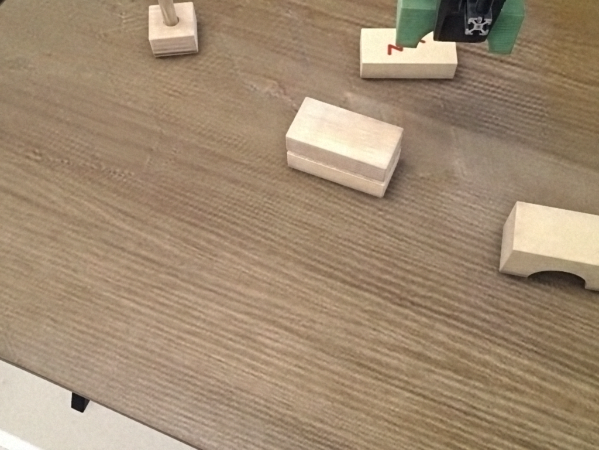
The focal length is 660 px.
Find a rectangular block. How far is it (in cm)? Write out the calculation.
Position in the image: (335, 130)
Edges: (293, 121), (395, 156)
Size in pixels = sqrt((395 - 293)^2 + (156 - 121)^2) = 108 px
Real size: about 6.1 cm
Depth = focal length * real size / size in pixels = 660 * 6.1 / 108 = 37.3 cm
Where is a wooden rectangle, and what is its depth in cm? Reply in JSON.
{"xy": [355, 181], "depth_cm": 38.4}
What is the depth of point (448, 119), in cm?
41.4
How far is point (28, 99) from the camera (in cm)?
42.7
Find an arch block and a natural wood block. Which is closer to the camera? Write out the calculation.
Arch block: pixel (574, 239), depth: about 34.2 cm
Natural wood block: pixel (167, 36), depth: about 42.5 cm
Depths: 34.2 < 42.5
Answer: arch block
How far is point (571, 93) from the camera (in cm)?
42.1
